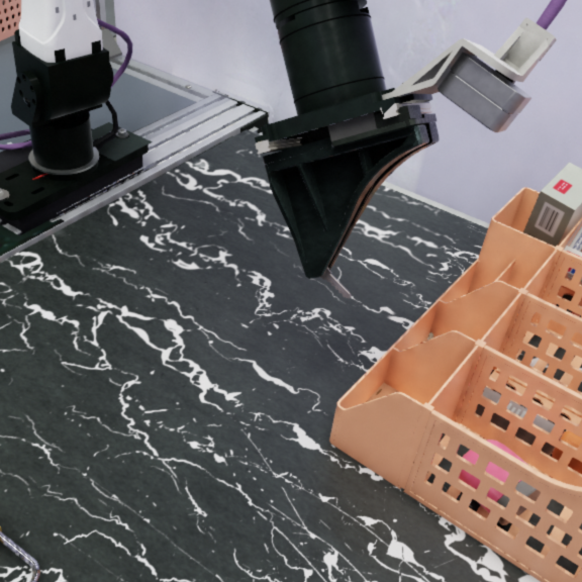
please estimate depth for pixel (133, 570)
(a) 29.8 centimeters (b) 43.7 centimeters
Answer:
b
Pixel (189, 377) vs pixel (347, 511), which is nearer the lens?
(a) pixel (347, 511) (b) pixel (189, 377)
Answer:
a
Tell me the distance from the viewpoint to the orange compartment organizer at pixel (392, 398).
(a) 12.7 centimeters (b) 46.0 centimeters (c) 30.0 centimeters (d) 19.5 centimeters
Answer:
b
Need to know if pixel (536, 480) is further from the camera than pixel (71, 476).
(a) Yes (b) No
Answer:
b
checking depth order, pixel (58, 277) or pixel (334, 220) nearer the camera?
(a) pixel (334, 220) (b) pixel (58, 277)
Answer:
a
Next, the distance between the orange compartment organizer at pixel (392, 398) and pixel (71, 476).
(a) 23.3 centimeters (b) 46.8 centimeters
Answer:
a
